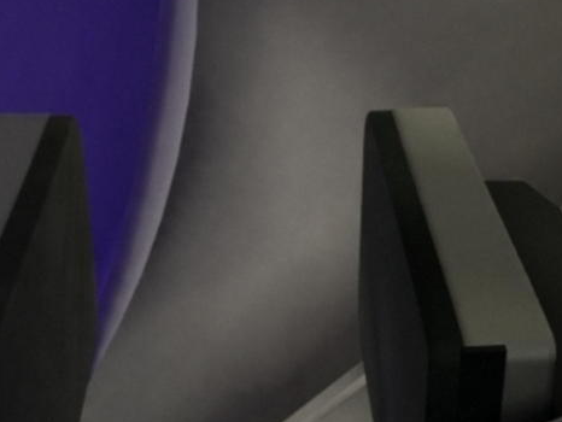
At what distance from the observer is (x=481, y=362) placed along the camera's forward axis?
0.06 metres

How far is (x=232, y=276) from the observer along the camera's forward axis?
0.595 feet

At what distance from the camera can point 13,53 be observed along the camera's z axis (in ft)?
0.68

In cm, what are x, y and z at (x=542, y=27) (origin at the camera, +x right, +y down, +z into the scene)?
(3.6, -2.5, 14.9)

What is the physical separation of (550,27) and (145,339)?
8.9cm

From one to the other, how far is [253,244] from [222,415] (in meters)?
0.03

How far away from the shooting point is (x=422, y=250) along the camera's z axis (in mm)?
64

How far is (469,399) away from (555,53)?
0.10 m

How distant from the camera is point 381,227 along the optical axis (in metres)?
0.08

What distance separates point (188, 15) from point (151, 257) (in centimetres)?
6.9

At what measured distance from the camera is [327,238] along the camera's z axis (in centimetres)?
17.0

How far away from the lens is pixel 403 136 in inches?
3.10

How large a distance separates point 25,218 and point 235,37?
0.388 feet

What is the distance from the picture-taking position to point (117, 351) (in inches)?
7.75

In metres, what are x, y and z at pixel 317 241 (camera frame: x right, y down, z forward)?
(0.006, 0.005, 0.171)

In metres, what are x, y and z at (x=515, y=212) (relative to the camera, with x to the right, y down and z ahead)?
(0.017, 0.000, 0.078)

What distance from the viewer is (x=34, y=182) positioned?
7.1 centimetres

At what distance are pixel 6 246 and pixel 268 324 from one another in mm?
115
